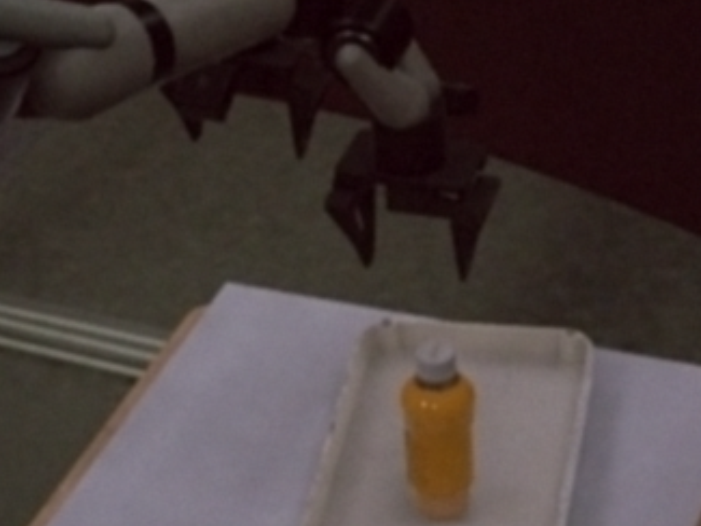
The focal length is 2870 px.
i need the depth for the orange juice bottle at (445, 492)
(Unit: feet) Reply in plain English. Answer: The orange juice bottle at (445, 492) lies at roughly 7.5 ft from the camera.
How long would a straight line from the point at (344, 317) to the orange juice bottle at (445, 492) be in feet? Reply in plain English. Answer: A string stretched from the point at (344, 317) to the orange juice bottle at (445, 492) would measure 1.1 ft.
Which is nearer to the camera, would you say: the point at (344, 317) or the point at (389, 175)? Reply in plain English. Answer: Of the two, the point at (344, 317) and the point at (389, 175), the one nearest the camera is the point at (389, 175).
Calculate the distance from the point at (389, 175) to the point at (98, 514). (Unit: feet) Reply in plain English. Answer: Measured in 3D, the distance from the point at (389, 175) to the point at (98, 514) is 1.4 ft.
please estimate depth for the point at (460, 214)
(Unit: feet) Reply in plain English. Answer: The point at (460, 214) has a depth from the camera of 7.0 ft.
